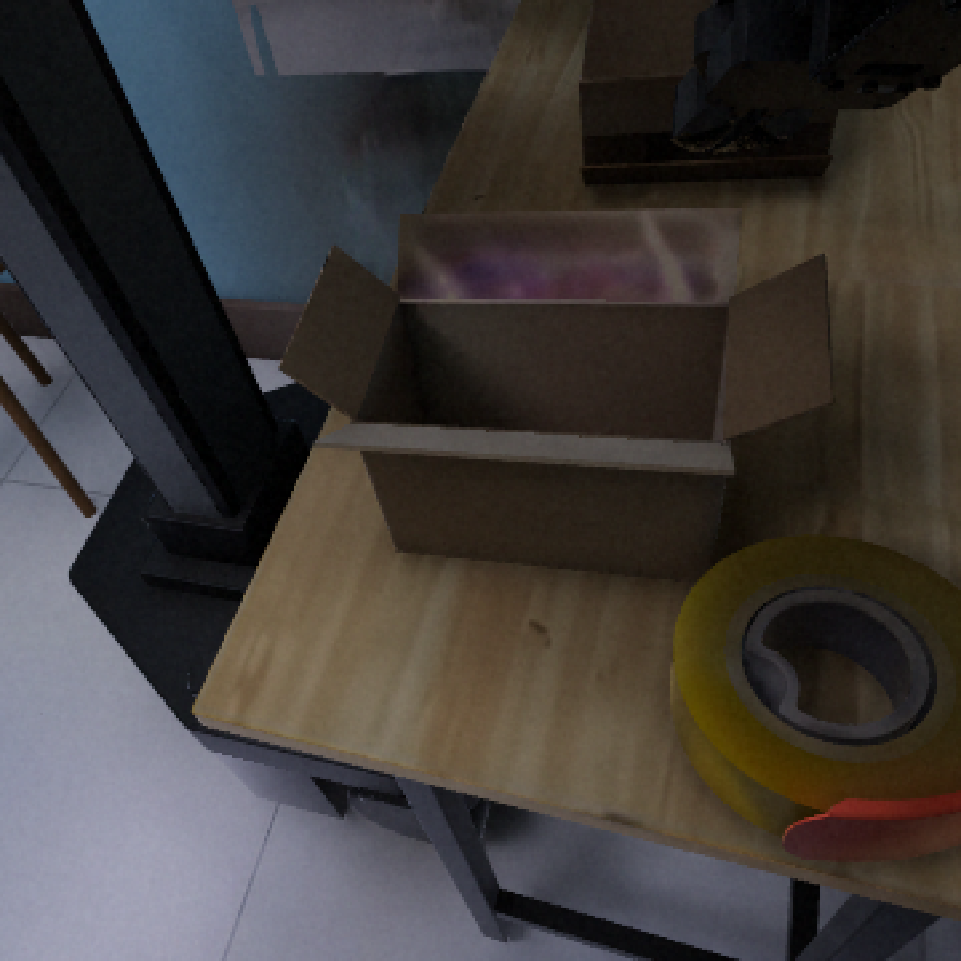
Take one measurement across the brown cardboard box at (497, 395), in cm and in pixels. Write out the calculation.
Real size ≈ 22.5 cm
Endpoints: (317, 395), (832, 395)
Apparent size = 832 − 317 = 515 px
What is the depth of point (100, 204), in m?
0.736
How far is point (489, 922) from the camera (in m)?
0.969
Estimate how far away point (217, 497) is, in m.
0.990
